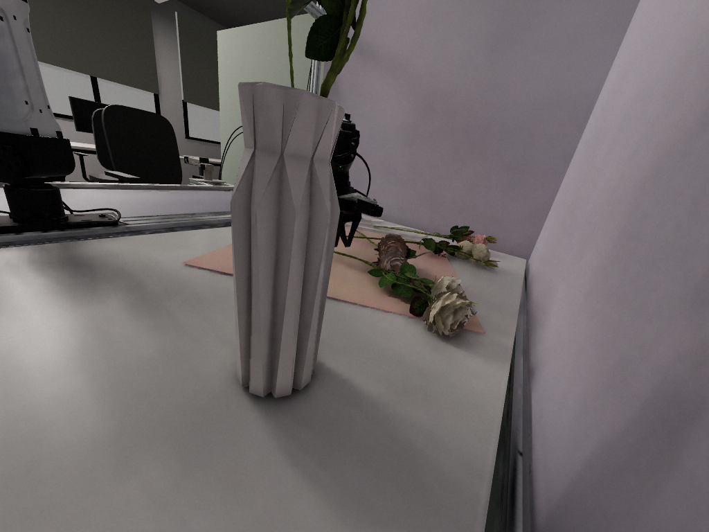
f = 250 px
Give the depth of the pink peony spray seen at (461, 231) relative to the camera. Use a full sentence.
Seen from the camera, the pink peony spray seen at (461, 231) lies at a depth of 87.5 cm.
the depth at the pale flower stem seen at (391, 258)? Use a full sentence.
Looking through the camera, the pale flower stem seen at (391, 258) is about 52.6 cm away.
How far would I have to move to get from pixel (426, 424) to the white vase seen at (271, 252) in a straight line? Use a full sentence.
The estimated distance from the white vase seen at (271, 252) to pixel (426, 424) is 20.2 cm.
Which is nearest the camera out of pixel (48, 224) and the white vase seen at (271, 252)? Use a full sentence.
Of pixel (48, 224) and the white vase seen at (271, 252), the lower depth value goes to the white vase seen at (271, 252).
